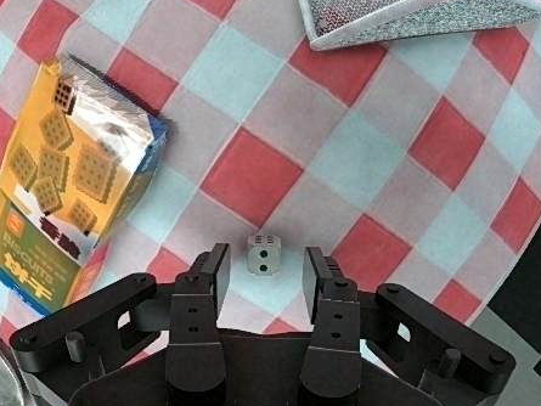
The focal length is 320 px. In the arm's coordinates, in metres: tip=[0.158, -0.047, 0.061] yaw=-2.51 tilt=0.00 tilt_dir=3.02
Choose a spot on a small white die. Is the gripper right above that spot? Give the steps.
Small white die: pixel (268, 259)
Spot straight below the gripper: (266, 261)
Offset right in the picture: about 0.000 m
Offset up in the picture: about 0.001 m
Picture right, in the arm's axes = (cos(yaw), sin(yaw)) = (cos(-2.51), sin(-2.51)) = (-0.807, -0.590)
Picture up, in the arm's axes = (-sin(yaw), cos(yaw)) = (0.590, -0.807)
Move = offset right * picture right + offset up * picture up = 0.000 * (-0.807, -0.590) + 0.001 * (0.590, -0.807) = (0.001, -0.001) m
Target = tip + move = (0.158, -0.047) + (0.001, -0.001) = (0.159, -0.048) m
Distance to move = sqrt(0.001^2 + (-0.001)^2) = 0.001 m
Lined up (within 0.02 m)? 0.001 < 0.02, so yes
